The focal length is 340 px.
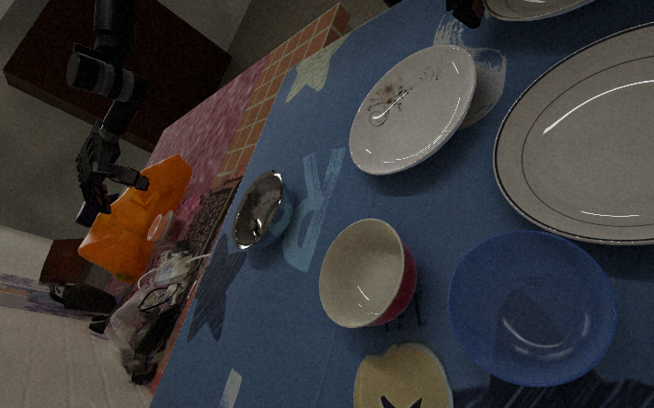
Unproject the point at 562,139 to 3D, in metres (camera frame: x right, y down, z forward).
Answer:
(0.191, -0.053, 0.273)

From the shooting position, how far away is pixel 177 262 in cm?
102.9

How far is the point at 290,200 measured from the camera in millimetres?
531

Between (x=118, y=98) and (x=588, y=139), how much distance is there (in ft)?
2.703

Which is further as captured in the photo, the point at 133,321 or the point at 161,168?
the point at 161,168

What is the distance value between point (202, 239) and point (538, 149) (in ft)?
3.061

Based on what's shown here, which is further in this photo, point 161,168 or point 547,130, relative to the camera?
point 161,168

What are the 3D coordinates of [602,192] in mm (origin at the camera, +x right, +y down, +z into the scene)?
(195, -8, 238)

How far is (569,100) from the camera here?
279 mm

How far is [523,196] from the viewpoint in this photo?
0.264 meters

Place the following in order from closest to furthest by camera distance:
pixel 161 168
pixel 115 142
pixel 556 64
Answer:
pixel 556 64, pixel 115 142, pixel 161 168

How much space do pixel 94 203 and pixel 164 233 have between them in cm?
27.6

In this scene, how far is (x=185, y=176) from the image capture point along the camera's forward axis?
4.042 ft

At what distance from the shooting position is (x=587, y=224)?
0.229 m

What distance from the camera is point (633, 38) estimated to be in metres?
0.248

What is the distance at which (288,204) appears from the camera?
524 millimetres

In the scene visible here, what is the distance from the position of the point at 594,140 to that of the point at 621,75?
0.054m

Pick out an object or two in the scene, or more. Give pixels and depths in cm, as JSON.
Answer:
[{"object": "steel bowl", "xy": [274, 198], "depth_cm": 60.4}, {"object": "clear blue plastic bowl", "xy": [501, 300], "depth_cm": 25.8}, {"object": "white plate", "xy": [432, 88], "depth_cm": 41.2}]
